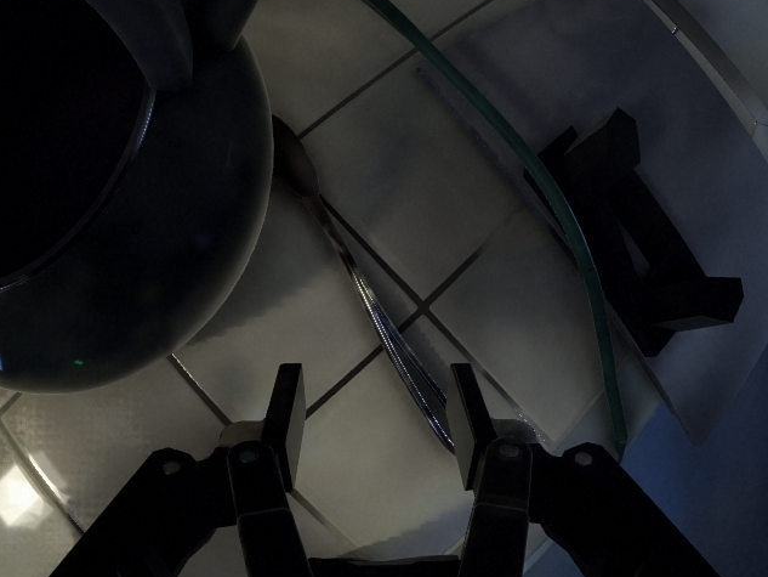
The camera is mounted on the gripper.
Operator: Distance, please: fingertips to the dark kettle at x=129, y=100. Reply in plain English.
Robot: The distance separating the dark kettle from the fingertips is 20.5 centimeters.
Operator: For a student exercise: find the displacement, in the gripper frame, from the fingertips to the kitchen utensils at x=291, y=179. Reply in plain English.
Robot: In the tool frame, the kitchen utensils are offset from the fingertips by 3.9 centimeters to the left, 4.4 centimeters up and 10.2 centimeters forward.
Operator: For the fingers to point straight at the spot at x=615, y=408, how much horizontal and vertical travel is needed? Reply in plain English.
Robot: To center the spot at x=615, y=408 on the tool axis, the gripper moves 13.4 centimeters to the right and 6.5 centimeters down.
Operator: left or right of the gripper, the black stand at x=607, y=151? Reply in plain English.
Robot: Aligning the TCP with the black stand requires a shift to the right.
